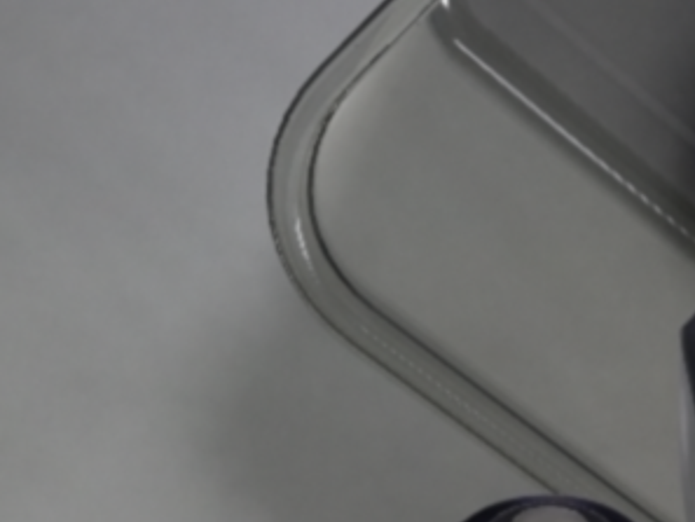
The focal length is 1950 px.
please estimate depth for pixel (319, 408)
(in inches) 10.6 inches
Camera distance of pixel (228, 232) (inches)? 10.0 inches
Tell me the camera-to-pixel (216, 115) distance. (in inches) 9.6 inches
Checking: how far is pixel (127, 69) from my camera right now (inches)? 9.5 inches
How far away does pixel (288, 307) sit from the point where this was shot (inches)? 10.2 inches
